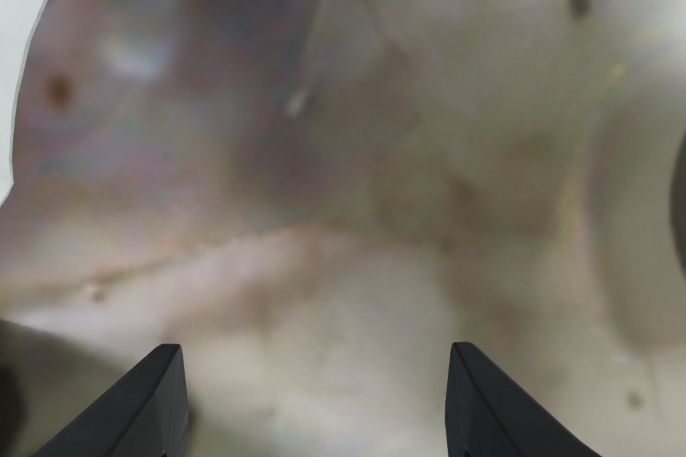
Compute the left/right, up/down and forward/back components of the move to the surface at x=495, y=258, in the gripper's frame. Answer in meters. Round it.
It's 0.04 m right, 0.03 m down and 0.08 m forward.
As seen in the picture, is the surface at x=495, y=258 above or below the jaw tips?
In the picture, the surface at x=495, y=258 is above the jaw tips.
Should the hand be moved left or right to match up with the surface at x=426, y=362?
Right, no doubt.
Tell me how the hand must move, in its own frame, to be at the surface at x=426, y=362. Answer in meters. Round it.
In the end effector's own frame, reaching the surface at x=426, y=362 takes a move of 0.03 m right, 0.06 m down and 0.07 m forward.
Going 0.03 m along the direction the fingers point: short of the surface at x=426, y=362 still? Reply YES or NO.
YES
